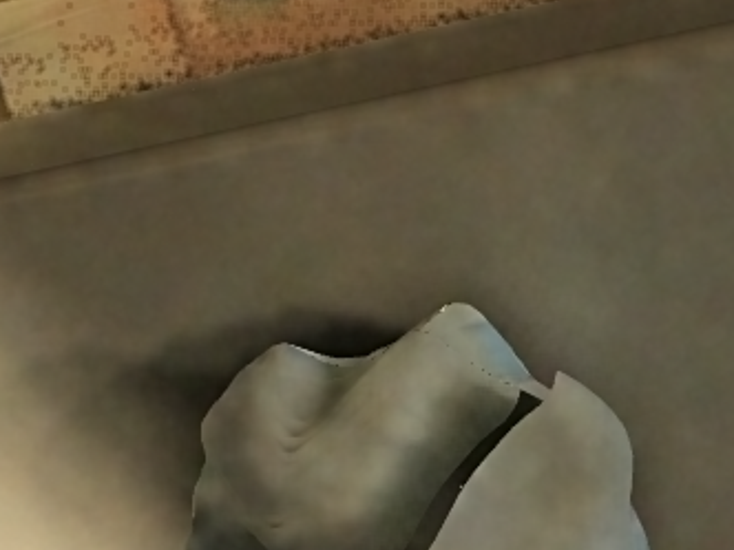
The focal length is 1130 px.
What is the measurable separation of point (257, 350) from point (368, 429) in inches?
1.09

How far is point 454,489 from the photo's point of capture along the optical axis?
137 millimetres

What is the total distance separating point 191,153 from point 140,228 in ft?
0.035

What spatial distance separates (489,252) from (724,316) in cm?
2.8

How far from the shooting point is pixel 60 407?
13.9 centimetres

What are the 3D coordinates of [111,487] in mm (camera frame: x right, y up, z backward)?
(-32, -26, -143)

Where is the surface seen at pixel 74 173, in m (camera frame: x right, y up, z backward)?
(-0.033, 0.011, -0.127)

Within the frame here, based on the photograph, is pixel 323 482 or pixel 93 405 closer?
pixel 323 482

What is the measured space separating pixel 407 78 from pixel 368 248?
0.020m

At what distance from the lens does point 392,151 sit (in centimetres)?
12.3

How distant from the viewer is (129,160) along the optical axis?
126 mm

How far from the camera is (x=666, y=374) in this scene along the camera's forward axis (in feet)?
0.432

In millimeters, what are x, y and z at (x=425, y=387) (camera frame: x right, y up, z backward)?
(6, -11, -113)

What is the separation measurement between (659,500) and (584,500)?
1.32 inches

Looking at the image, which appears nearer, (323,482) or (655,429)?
(323,482)

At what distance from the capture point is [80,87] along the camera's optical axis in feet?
0.606

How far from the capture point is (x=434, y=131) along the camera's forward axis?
0.399ft

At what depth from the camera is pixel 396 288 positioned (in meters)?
0.129

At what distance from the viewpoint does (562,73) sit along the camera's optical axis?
119 millimetres
